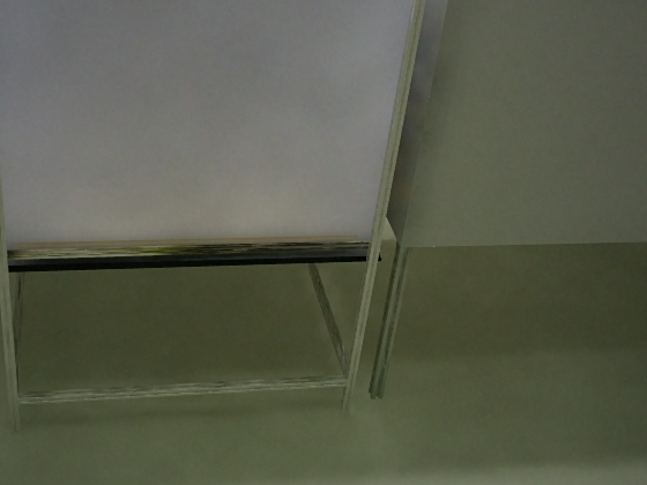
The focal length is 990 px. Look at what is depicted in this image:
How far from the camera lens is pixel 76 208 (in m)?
2.912

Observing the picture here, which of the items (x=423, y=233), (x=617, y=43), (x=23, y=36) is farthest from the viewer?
(x=423, y=233)

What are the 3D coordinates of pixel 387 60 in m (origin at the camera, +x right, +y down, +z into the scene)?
(0.185, -0.524, 2.849)

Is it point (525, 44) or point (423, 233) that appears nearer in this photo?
point (525, 44)

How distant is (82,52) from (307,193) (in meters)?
0.815

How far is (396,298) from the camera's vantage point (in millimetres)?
3433

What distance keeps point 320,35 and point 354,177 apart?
49.1 centimetres

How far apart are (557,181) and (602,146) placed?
178 millimetres

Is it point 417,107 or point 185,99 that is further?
point 417,107

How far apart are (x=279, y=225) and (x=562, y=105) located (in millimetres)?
947

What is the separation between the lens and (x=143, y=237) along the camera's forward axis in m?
3.019

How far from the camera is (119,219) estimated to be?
2965 millimetres

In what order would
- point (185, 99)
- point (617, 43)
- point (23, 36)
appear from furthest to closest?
point (617, 43), point (185, 99), point (23, 36)

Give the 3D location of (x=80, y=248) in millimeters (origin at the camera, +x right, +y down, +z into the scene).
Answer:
(-742, 19, 2986)

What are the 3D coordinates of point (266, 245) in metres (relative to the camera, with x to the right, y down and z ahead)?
(-0.181, 0.009, 3.124)

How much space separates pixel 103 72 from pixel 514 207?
1397mm

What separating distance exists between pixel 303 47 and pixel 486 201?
84.2 centimetres

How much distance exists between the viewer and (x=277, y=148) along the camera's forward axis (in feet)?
9.643

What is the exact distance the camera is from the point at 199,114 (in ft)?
9.257

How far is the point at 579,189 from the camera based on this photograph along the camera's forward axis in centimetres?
326.3

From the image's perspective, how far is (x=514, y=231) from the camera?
330.9cm

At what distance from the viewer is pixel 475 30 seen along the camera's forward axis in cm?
285.0
